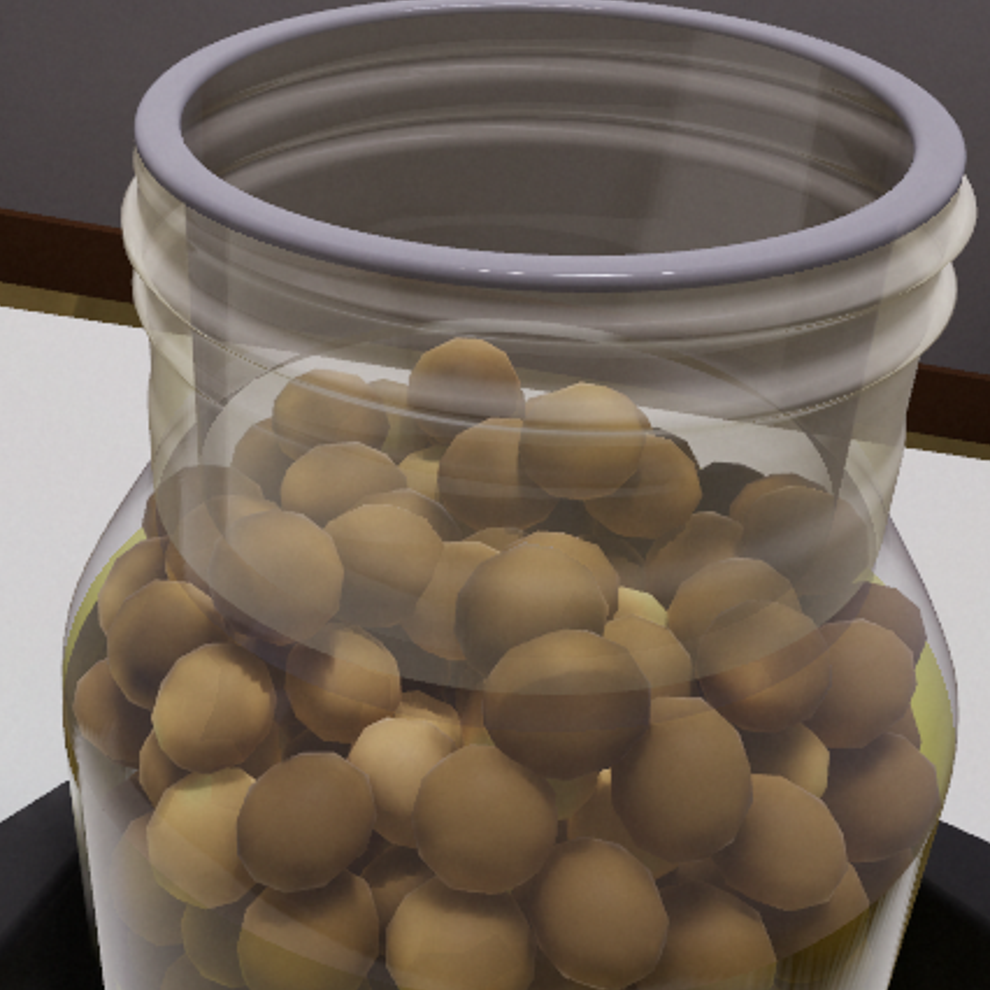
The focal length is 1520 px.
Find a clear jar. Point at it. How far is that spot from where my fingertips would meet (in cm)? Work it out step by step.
Where the fingertips would meet: pixel (428, 851), depth ≈ 10.9 cm
Clear jar: pixel (626, 384), depth ≈ 5.4 cm
Forward = object depth − fingertip depth = 5.4 − 10.9 = -5.5 cm
Right of the fingertips ≈ 0.2 cm
Down from the fingertips ≈ -3.0 cm
Total distance = √(forward² + right² + down²) = √((-5.5)² + 0.2² + (-3.0)²) = 6.3 cm
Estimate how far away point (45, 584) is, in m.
0.20
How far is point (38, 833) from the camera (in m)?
0.09
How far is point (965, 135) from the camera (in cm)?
145.6
